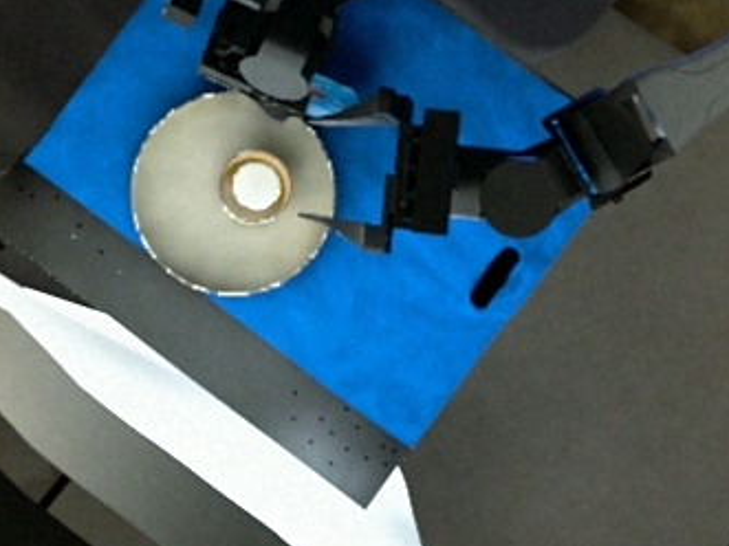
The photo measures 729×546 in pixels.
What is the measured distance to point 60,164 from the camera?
4.910 ft

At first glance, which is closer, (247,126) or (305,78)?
(305,78)

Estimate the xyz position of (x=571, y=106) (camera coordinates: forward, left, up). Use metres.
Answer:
(1.154, -0.156, 0.125)

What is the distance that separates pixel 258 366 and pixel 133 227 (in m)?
0.186

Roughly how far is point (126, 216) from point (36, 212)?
89mm

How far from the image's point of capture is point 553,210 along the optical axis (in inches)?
42.88

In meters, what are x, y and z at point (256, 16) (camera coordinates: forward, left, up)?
(1.268, 0.090, 0.214)

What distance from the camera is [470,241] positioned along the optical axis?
1.531 m

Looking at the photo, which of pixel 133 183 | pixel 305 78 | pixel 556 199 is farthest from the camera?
pixel 133 183

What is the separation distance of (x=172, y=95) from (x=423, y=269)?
11.96 inches

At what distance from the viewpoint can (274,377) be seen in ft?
4.989

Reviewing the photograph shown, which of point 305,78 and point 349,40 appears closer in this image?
point 305,78

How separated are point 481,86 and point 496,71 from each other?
2.2 cm

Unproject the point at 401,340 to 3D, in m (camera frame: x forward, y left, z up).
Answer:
(1.528, -0.037, -0.067)

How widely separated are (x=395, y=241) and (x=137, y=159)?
0.268 metres

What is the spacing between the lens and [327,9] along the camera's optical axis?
1.170 m

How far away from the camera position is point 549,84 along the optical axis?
1.536 metres

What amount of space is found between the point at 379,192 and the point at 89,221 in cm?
29.0

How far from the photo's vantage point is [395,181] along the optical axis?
114.5 centimetres

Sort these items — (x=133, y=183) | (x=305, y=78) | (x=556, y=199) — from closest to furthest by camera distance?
(x=556, y=199) < (x=305, y=78) < (x=133, y=183)

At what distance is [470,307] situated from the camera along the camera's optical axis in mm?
1532

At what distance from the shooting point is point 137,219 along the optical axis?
4.857 ft

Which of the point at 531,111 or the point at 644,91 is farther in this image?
the point at 531,111
